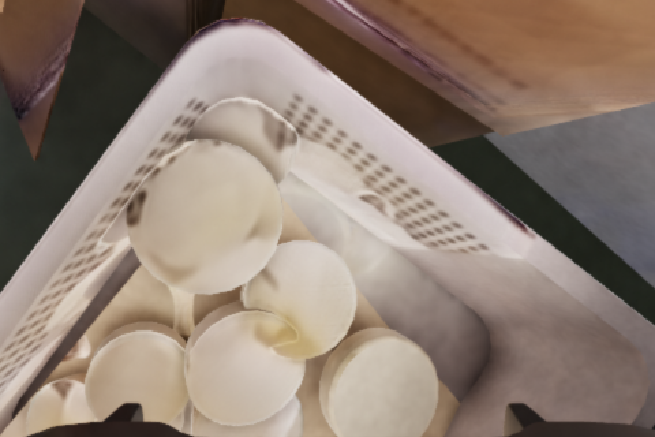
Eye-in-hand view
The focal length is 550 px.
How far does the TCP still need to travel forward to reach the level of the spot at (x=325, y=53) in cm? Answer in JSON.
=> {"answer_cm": 36.4}
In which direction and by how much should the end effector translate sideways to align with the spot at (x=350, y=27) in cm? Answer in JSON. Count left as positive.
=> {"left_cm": -2.2}
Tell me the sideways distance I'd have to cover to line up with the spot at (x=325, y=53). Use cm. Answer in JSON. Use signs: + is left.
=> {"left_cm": -0.6}
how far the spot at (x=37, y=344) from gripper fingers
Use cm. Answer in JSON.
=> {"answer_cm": 27.1}
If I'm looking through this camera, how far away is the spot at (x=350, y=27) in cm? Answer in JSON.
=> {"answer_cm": 39.1}
